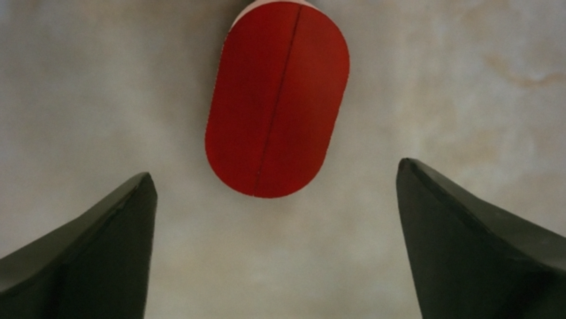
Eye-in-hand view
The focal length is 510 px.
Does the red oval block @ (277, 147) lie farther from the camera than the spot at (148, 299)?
No

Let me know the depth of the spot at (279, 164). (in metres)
0.168

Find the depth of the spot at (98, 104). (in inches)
7.6

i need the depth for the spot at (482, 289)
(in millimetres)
93

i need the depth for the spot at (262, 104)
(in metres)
0.161

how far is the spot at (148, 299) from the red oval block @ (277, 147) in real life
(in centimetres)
10.3

